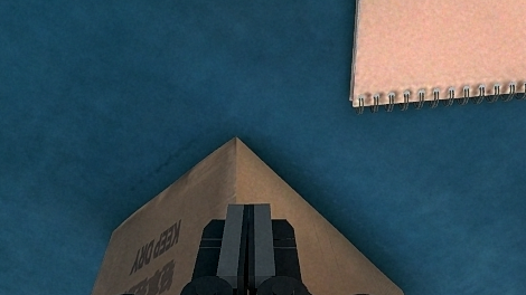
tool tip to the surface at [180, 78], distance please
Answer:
about 6.0 inches
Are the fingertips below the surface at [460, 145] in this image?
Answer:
yes
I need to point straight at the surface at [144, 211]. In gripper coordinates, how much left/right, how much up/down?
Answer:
3.2 inches to the left, 3.3 inches down
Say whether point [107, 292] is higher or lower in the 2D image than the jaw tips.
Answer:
lower
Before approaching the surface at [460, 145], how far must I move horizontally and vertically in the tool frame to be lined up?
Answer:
5.8 inches to the right, 1.5 inches down
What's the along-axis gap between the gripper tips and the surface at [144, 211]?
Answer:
about 5.9 inches
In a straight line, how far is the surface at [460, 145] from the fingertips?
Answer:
about 8.8 inches
